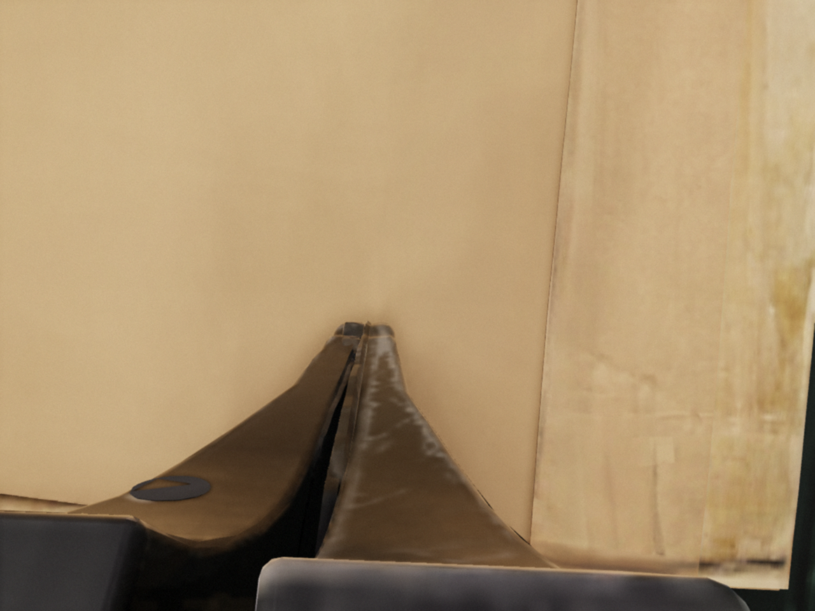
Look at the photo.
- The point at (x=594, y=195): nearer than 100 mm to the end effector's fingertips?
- yes
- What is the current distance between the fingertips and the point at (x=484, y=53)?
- about 64 mm
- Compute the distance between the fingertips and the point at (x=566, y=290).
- about 46 mm
